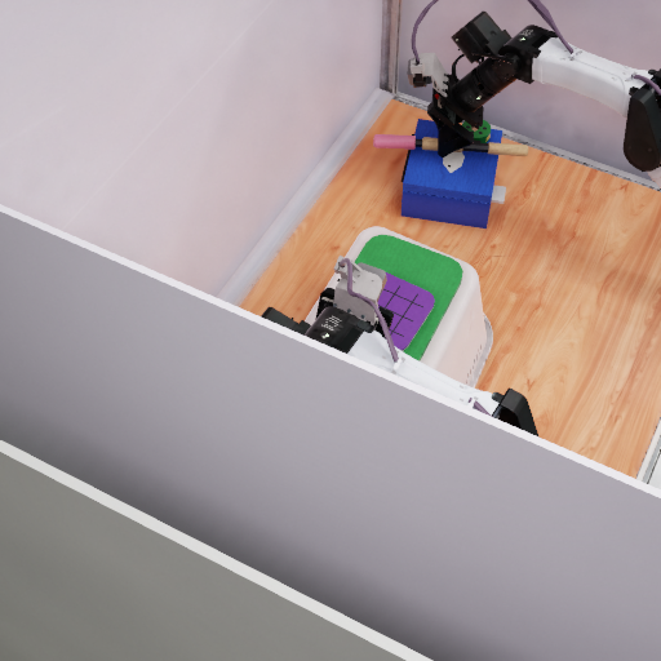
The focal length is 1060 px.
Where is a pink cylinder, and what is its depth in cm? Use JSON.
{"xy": [381, 140], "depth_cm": 189.0}
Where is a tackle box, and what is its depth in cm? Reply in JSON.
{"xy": [456, 187], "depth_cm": 184.6}
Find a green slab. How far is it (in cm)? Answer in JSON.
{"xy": [396, 252], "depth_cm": 163.2}
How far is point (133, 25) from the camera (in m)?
1.28
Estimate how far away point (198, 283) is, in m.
1.73
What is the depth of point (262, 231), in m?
1.89
